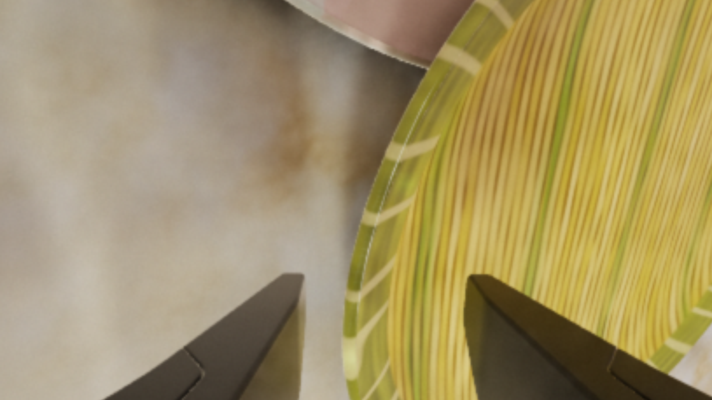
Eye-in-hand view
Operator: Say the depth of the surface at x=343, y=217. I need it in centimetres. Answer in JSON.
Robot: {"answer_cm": 13.7}
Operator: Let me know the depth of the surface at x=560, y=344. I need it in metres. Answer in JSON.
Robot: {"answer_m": 0.077}
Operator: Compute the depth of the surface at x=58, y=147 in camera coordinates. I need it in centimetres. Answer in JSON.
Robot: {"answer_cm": 10.3}
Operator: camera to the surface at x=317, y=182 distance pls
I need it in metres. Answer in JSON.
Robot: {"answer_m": 0.130}
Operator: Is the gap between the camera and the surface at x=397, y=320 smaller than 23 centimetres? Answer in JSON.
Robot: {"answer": true}
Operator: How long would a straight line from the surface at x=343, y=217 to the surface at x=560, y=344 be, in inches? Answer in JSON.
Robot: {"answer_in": 2.7}
